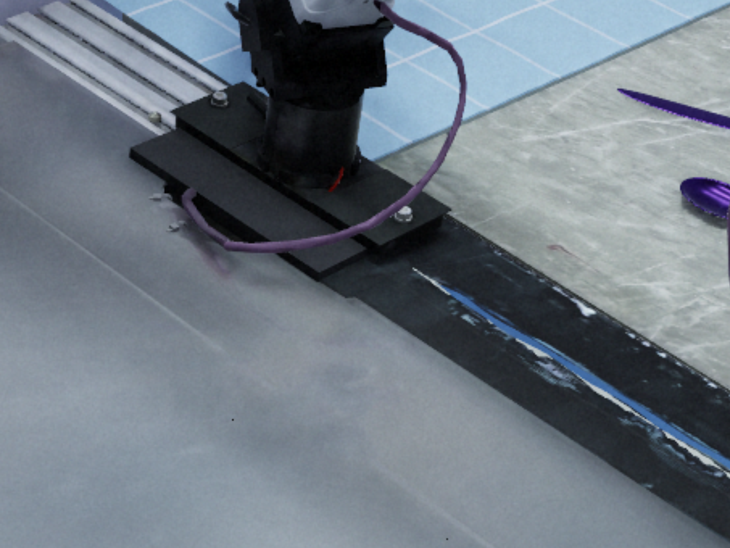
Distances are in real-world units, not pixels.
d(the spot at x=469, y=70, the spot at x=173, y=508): 0.55 m
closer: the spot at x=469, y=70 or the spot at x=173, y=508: The spot at x=173, y=508
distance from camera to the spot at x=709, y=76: 1.62 m
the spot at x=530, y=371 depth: 1.27 m
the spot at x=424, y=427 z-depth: 1.22 m
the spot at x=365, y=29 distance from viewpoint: 1.34 m
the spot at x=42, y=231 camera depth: 1.33 m
